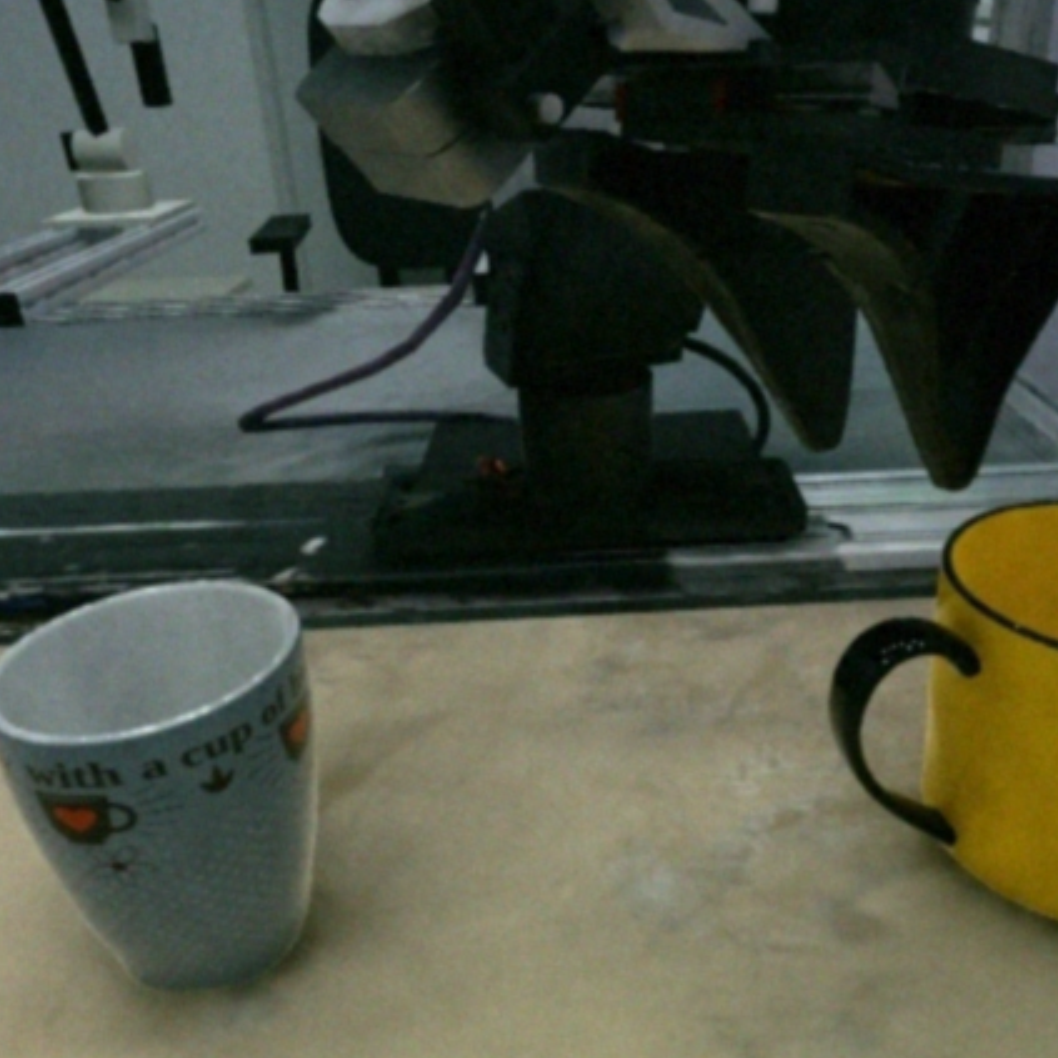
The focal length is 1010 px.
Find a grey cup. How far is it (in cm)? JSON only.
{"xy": [211, 829], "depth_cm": 22.2}
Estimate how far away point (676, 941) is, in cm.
26.4
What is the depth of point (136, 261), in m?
1.13
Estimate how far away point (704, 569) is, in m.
0.45
